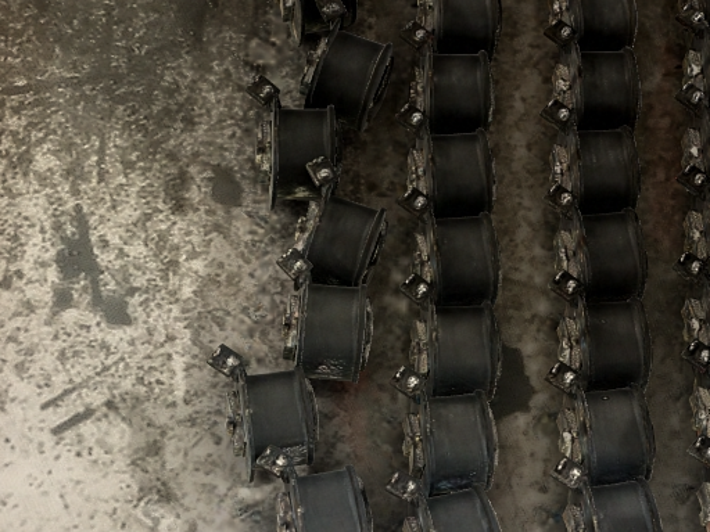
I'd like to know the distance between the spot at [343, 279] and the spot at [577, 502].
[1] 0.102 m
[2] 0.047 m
1

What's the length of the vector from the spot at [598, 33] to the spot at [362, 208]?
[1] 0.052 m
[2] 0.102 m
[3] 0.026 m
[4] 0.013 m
2

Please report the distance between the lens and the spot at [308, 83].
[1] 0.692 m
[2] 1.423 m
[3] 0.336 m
1

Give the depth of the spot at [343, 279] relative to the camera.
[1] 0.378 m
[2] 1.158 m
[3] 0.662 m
3

